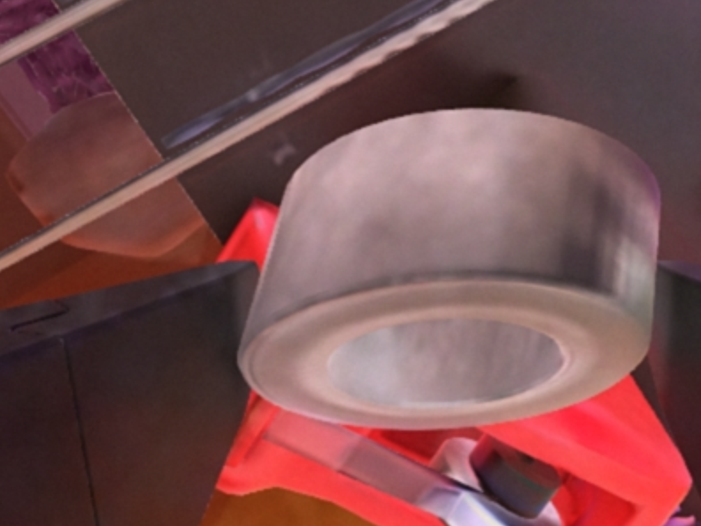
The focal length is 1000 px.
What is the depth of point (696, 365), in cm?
10.7
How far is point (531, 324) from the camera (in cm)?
10.7
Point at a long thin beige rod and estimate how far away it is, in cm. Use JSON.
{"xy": [195, 151], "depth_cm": 27.6}
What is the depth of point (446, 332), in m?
0.135
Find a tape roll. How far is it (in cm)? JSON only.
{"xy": [462, 289], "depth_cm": 9.8}
